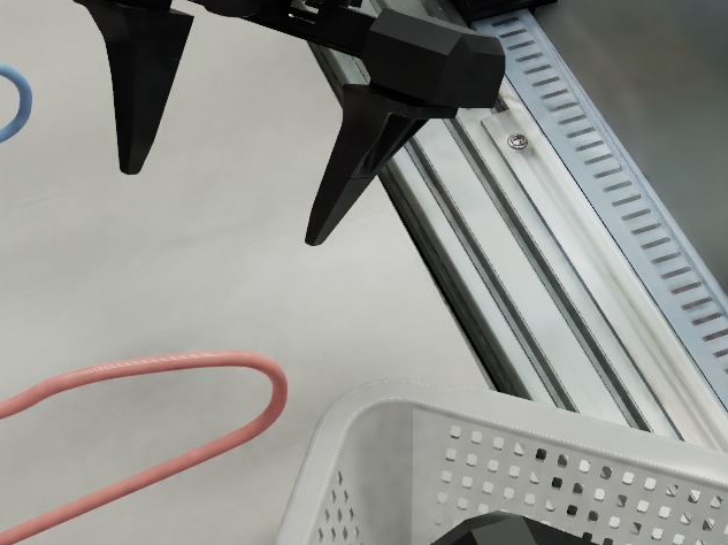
Compare the depth of the point at x=197, y=123 and the pink hanger at x=127, y=485; which is closer to the camera? Tell me briefly.
The pink hanger at x=127, y=485, I think.

Compare the depth of the white plastic basket at x=372, y=443 and the point at x=575, y=30; which is closer to the camera? Tell me briefly.
The white plastic basket at x=372, y=443, I think.

Compare the depth of the point at x=583, y=458 and the blue hanger at x=4, y=136; which is closer to the camera? Tell me briefly.
The blue hanger at x=4, y=136, I think.

Compare the depth of the point at x=622, y=2 and the point at x=239, y=239; which is closer to the camera? Tell me briefly.
The point at x=239, y=239, I think.

